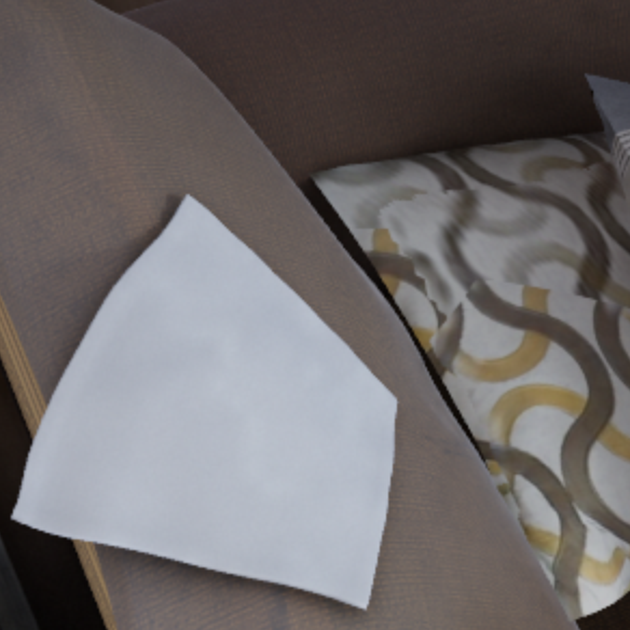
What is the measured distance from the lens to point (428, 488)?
0.98 m

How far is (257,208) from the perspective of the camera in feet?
3.47

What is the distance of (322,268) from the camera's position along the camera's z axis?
1.07m

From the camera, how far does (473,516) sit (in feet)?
3.28

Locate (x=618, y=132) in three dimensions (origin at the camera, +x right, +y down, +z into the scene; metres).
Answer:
(0.243, -0.146, 1.173)

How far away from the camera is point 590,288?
4.003 ft

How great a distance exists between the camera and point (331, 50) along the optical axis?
125.2cm

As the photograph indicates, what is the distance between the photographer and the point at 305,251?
1.07 metres

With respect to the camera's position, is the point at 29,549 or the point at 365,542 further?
the point at 29,549

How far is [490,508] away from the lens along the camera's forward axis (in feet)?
3.40

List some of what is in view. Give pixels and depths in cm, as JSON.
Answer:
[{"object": "white cloth", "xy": [231, 389], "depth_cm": 89.7}]

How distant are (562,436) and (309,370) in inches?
10.75

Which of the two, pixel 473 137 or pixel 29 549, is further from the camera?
pixel 29 549

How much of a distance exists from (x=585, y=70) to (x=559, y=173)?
0.10 metres

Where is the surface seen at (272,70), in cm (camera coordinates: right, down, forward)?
(-3.5, -20.6, 123.9)

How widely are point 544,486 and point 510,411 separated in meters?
0.07

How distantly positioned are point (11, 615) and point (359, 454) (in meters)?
0.76

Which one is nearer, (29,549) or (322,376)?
(322,376)
